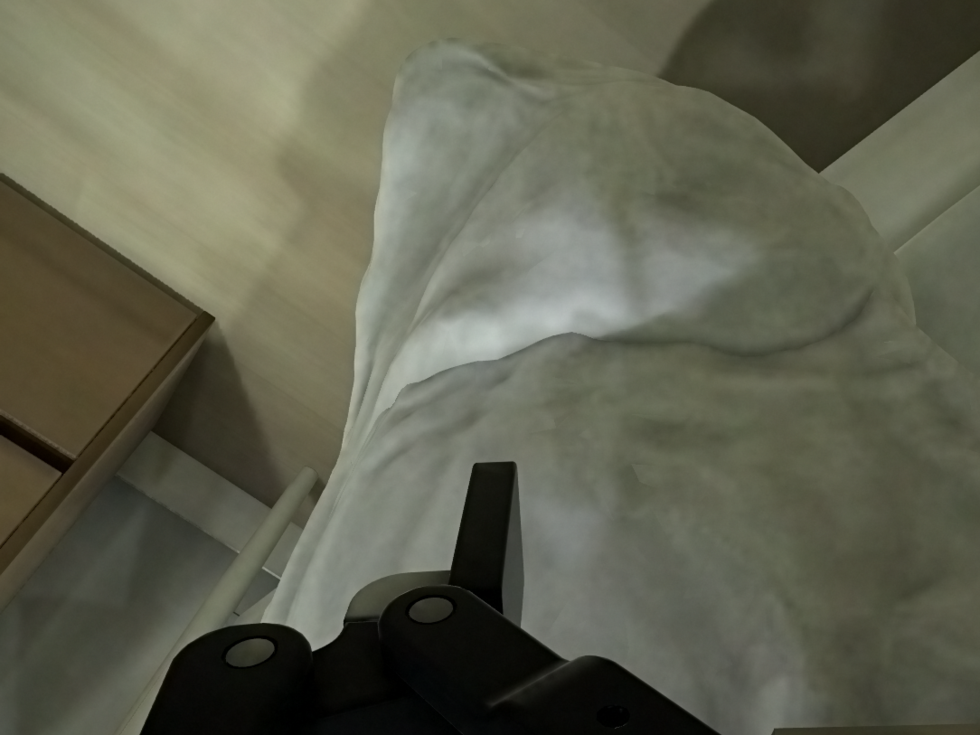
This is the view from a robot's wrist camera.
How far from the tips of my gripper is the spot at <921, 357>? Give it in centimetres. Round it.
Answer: 11 centimetres
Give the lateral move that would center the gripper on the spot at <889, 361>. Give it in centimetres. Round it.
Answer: 5 centimetres right
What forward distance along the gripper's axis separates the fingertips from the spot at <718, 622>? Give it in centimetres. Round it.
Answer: 3 centimetres
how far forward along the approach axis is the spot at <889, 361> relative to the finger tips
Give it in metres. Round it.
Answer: 0.10 metres
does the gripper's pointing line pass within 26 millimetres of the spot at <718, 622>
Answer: No
